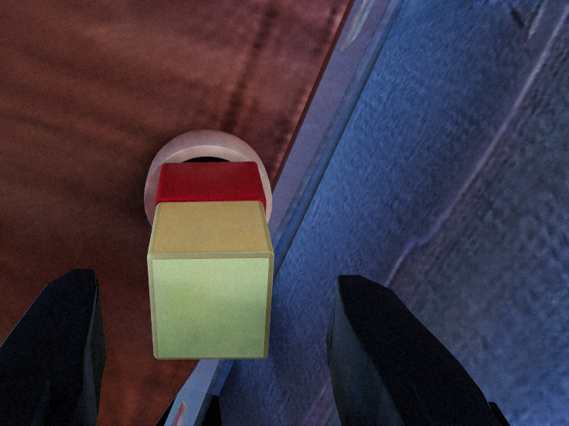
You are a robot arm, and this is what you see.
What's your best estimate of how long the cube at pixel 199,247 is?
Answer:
4.0 centimetres
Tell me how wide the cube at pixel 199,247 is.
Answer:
2.9 centimetres
